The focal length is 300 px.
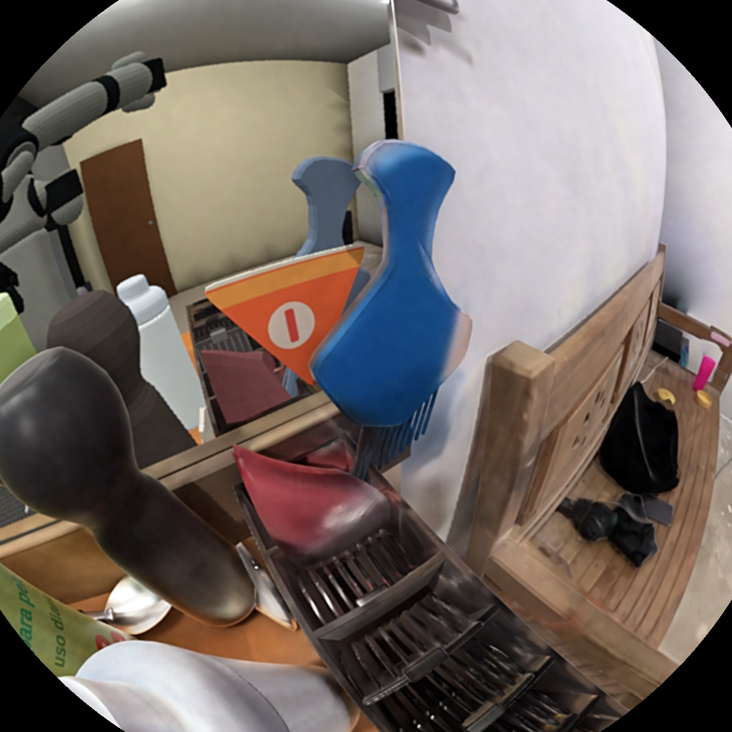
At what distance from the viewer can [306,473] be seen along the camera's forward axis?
0.101 meters

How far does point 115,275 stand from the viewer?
0.251ft

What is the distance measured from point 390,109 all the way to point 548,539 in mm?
831

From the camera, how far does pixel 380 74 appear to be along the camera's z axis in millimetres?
89

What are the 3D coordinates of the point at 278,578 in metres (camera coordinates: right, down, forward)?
(-0.033, 0.082, 0.092)

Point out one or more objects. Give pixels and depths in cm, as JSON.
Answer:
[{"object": "blue plastic comb", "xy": [376, 345], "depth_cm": 10.9}]

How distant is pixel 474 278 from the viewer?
0.198 meters

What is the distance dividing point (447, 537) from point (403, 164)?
0.603 metres

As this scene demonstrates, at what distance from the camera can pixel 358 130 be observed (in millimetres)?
100

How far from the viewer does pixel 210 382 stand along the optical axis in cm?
11.8

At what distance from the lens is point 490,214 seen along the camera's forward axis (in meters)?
0.179

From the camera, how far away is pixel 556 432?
350mm

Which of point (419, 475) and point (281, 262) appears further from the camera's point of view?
point (419, 475)

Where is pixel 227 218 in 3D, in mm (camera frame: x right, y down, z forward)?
(-50, -53, 92)

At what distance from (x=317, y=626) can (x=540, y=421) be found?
0.253m

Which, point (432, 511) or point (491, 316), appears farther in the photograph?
point (432, 511)

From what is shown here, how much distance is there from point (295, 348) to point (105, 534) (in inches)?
4.35

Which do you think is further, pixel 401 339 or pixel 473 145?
pixel 473 145
